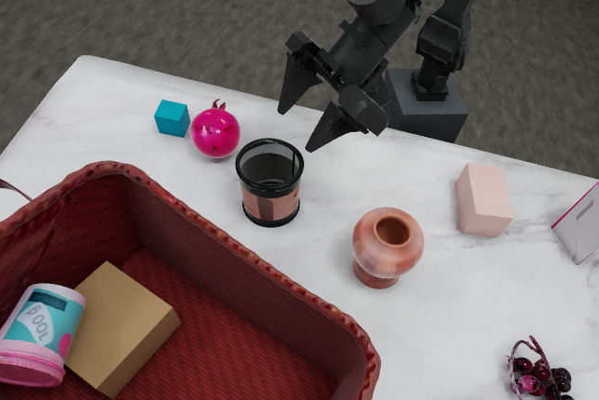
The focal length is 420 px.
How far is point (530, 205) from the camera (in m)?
0.721
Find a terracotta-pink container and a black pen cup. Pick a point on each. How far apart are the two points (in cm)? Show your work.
Terracotta-pink container: pixel (396, 233), depth ≈ 58.2 cm
Black pen cup: pixel (262, 202), depth ≈ 57.4 cm
Gap across the image ≈ 19.1 cm
Depth gap = 58.2 − 57.4 = 0.8 cm
Distance = √(gap across the image² + depth gap²) = √(19.1² + 0.8²) = 19.1 cm
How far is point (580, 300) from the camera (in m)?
0.629
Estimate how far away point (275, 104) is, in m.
0.786
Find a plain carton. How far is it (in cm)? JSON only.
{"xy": [124, 333], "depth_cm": 45.8}
